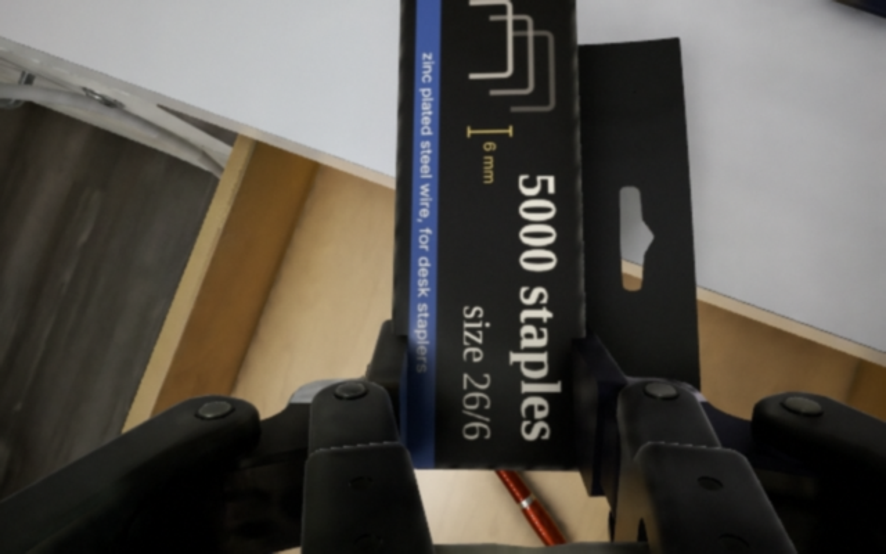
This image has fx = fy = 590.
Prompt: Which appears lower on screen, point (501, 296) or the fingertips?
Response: the fingertips

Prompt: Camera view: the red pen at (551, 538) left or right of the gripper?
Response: right

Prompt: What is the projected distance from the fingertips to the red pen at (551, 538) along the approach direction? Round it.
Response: 17 cm

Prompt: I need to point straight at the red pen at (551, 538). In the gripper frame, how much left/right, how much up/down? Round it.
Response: 5 cm right, 18 cm down

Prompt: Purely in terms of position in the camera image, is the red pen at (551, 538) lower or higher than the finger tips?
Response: lower

